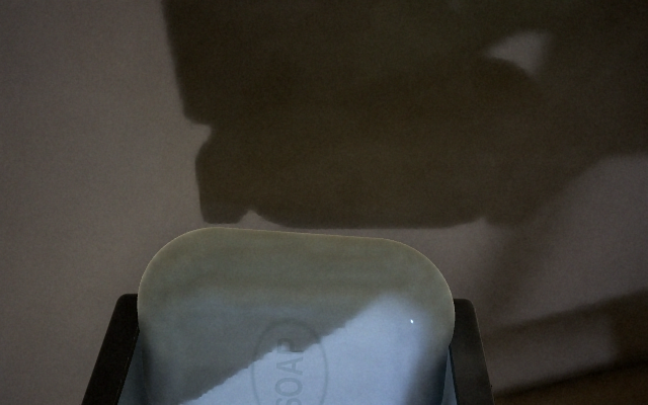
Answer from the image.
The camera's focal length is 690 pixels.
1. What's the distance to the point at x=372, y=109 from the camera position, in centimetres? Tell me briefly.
It's about 14 cm away.
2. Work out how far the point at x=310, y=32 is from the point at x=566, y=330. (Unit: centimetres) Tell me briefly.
Approximately 11 cm.
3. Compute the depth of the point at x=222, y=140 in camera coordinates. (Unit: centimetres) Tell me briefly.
It's 15 cm away.
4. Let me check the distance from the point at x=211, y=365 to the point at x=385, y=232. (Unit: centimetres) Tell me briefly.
My estimate is 6 cm.
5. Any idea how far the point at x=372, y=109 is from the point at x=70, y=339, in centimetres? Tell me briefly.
My estimate is 11 cm.
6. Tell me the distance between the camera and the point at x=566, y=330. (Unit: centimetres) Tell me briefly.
Estimated at 18 cm.
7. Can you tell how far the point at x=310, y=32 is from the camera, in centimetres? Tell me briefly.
Around 13 cm.
